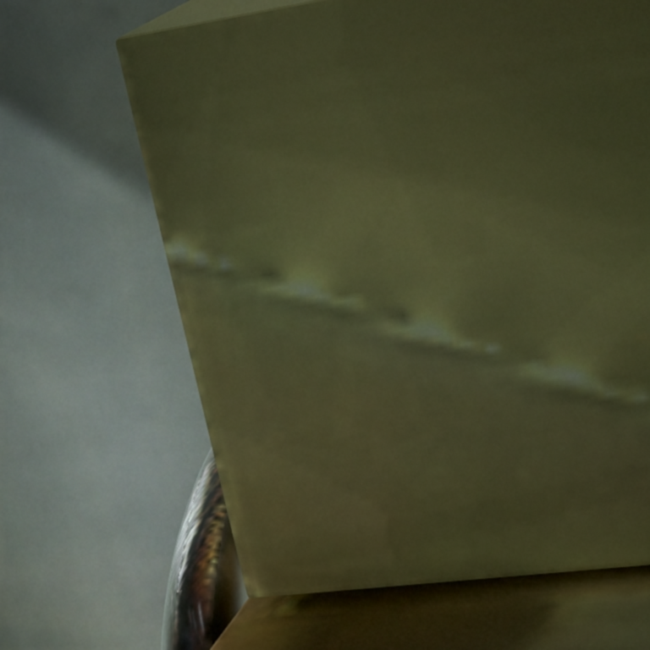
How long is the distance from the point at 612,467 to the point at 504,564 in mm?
29

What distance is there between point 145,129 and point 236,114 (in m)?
0.018

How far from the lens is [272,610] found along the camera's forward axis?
1.417ft

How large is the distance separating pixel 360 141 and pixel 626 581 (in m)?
0.094

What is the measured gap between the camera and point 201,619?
1.461 ft

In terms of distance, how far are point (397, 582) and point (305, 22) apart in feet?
0.353

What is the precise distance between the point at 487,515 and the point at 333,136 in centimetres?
7.6

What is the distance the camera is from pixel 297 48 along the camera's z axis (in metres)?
0.387

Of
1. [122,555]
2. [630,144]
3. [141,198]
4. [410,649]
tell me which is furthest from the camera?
[122,555]

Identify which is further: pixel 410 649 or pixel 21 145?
pixel 21 145

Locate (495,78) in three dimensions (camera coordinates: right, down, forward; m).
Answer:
(0.029, -0.042, 0.378)

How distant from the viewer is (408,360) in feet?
1.315

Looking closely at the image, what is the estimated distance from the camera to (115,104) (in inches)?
21.09

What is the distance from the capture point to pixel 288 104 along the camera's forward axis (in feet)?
1.284

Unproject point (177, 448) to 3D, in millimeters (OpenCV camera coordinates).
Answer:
(-38, 32, 563)

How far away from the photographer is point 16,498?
58.4 centimetres

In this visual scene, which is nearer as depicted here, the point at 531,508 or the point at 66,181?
the point at 531,508

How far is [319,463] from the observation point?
16.29 inches

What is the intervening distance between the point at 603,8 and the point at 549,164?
0.095 ft

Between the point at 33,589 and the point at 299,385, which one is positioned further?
the point at 33,589

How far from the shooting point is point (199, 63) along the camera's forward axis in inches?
15.52

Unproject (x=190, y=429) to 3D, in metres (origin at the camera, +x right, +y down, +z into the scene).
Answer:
(-0.034, 0.027, 0.560)

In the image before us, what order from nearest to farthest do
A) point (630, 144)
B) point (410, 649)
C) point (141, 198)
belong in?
point (630, 144), point (410, 649), point (141, 198)
